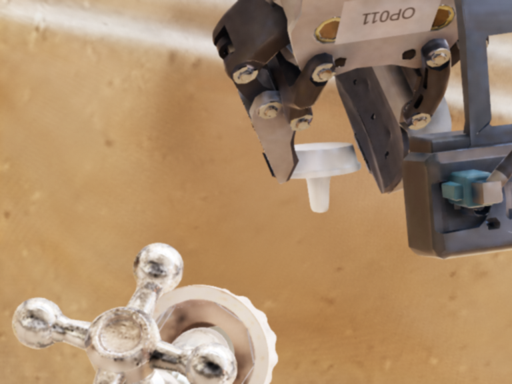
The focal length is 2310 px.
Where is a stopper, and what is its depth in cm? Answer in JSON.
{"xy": [327, 161], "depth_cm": 85.1}
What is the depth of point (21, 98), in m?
1.007
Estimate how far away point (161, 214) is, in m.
1.035
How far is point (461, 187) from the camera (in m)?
0.709
